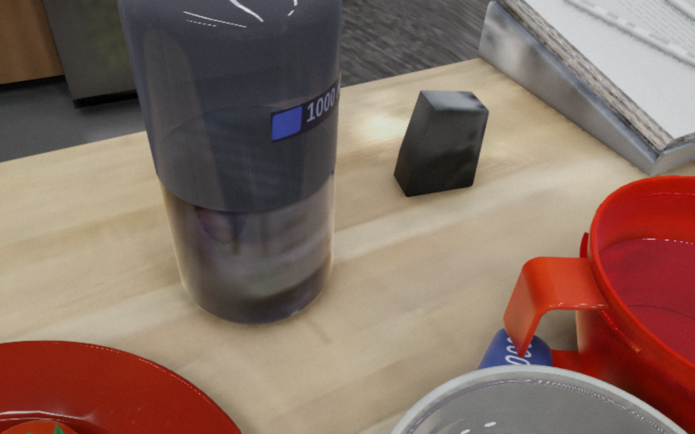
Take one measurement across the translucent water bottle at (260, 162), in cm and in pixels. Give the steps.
Real size ≈ 8.3 cm
Endpoints: (153, 162), (336, 162)
Size in pixels = 336 - 153 = 183 px
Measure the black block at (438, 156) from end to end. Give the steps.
Real size ≈ 7.3 cm
Endpoints: (430, 193), (453, 90)
Size in pixels = √((453 - 430)² + (193 - 90)²) = 106 px
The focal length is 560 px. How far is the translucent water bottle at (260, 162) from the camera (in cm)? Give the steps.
Depth = focal length × real size / size in pixels = 560 × 8.3 / 183 = 25.4 cm
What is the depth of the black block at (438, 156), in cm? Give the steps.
Depth = focal length × real size / size in pixels = 560 × 7.3 / 106 = 38.6 cm
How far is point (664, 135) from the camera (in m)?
0.414
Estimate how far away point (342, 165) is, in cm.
42.2
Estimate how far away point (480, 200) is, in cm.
40.0
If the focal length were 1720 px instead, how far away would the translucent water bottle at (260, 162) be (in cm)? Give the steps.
Depth = focal length × real size / size in pixels = 1720 × 8.3 / 183 = 78.0 cm
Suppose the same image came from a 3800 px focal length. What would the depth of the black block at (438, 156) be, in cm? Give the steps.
Depth = focal length × real size / size in pixels = 3800 × 7.3 / 106 = 261.7 cm
